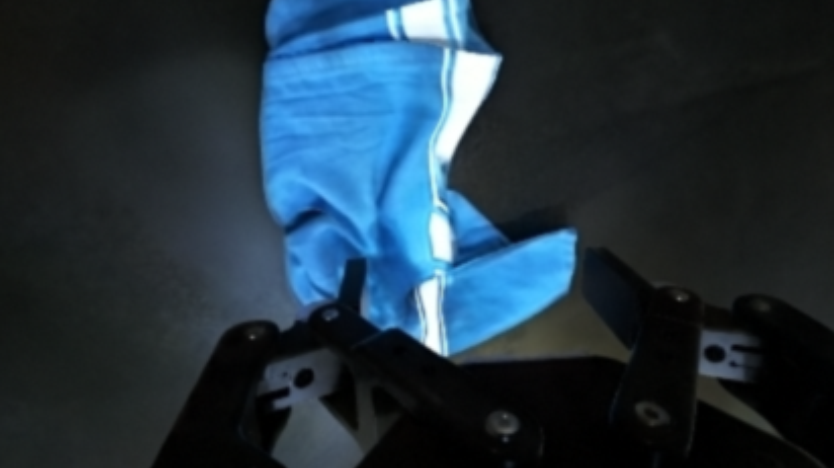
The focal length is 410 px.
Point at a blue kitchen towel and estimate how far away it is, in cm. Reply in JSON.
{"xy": [395, 108], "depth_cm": 24.2}
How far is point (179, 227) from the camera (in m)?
0.276
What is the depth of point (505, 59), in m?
0.274
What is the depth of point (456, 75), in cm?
24.3
